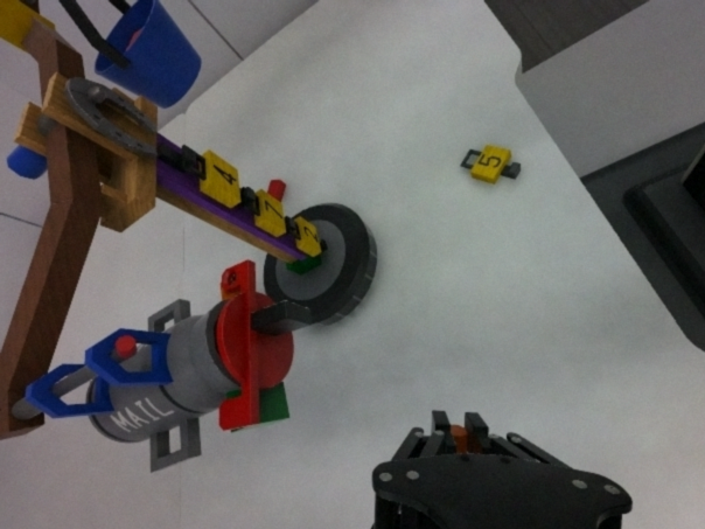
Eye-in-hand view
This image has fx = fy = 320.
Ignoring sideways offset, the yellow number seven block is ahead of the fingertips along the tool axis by ten centimetres.
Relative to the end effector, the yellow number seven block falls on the left.
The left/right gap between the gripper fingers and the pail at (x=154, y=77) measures twenty-four centimetres to the left.
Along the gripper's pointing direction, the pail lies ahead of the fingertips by nine centimetres.
